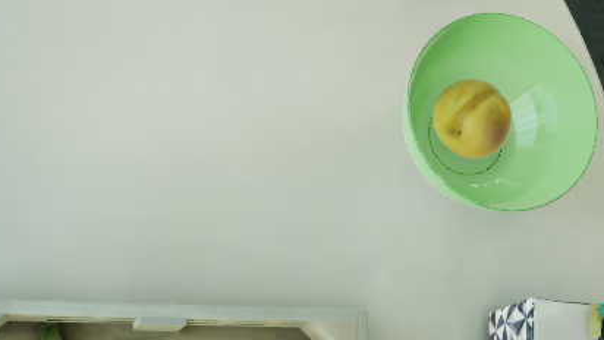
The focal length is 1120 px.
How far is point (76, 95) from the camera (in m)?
0.818
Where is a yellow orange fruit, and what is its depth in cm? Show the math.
Position in the image: (474, 125)
Opposite edges: (444, 90), (501, 147)
Apparent span = sqrt((501 - 444)**2 + (147 - 90)**2) = 81 px
Actual span ~ 6.2 cm
Distance = focal length * actual span / apparent span = 1120 * 6.2 / 81 = 85.7 cm
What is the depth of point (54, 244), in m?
0.783
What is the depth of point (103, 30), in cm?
83.8
